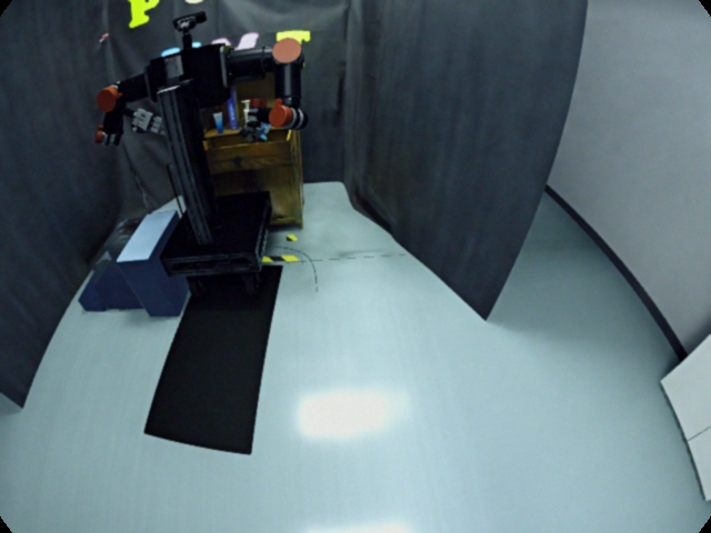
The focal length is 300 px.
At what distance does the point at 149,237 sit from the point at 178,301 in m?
0.39

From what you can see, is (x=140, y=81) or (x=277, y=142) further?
(x=277, y=142)

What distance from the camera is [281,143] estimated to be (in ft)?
4.59

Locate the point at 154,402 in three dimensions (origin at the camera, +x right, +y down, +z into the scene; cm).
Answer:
(-92.4, 62.7, 106.5)

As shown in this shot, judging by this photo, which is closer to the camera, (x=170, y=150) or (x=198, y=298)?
(x=170, y=150)

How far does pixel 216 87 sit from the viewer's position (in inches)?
39.47

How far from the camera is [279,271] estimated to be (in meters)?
1.73

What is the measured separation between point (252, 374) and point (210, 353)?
25.7 cm

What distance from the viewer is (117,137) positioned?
1177mm

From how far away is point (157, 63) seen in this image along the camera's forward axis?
2.832ft

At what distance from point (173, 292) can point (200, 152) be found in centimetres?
76.6

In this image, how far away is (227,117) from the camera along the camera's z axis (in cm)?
170.8

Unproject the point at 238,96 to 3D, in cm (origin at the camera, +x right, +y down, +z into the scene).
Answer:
(-78.0, -113.5, 166.7)

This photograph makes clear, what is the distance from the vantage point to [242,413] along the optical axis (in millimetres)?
1092

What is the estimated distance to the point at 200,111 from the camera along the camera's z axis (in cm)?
101.2

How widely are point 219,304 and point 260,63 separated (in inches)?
48.18

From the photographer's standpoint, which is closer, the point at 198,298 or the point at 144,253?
the point at 144,253
